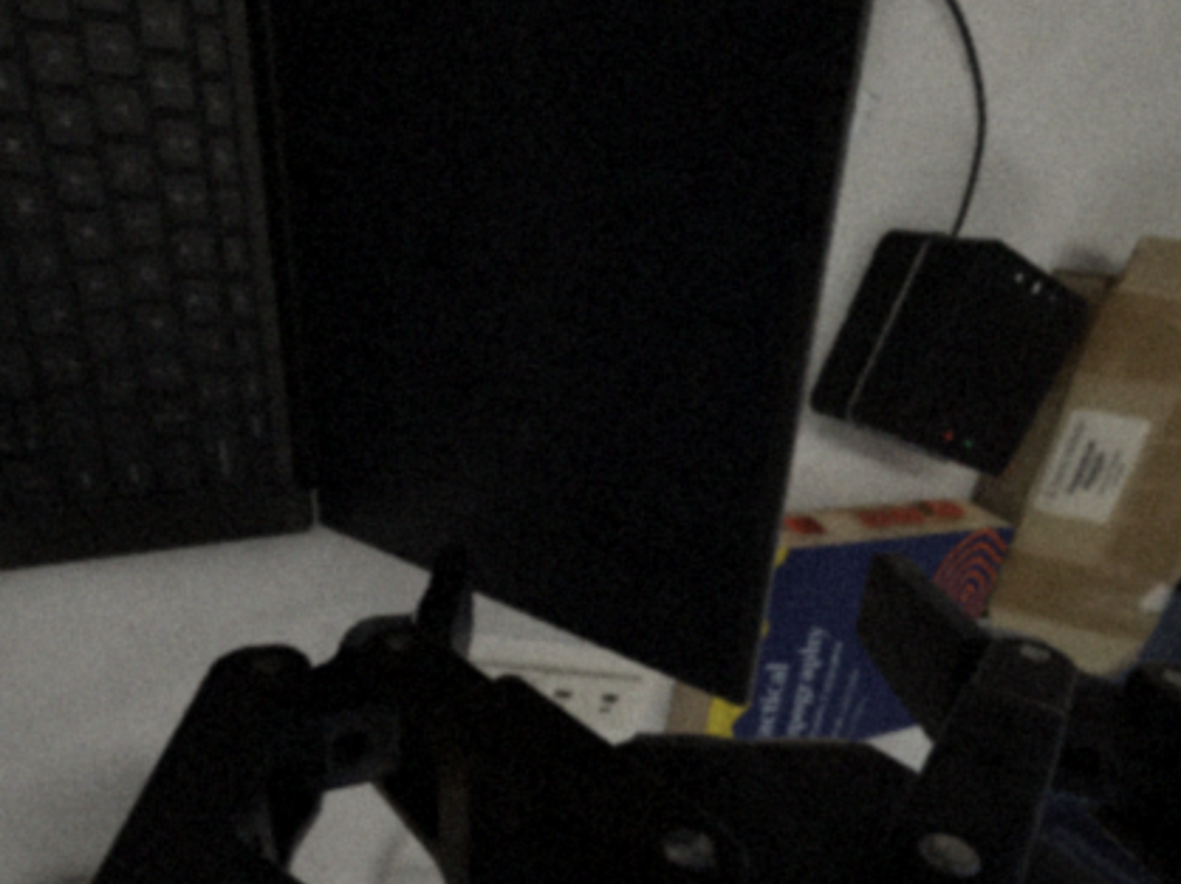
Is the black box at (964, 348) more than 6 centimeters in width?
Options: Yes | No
Yes
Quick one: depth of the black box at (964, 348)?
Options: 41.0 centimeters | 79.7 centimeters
41.0 centimeters
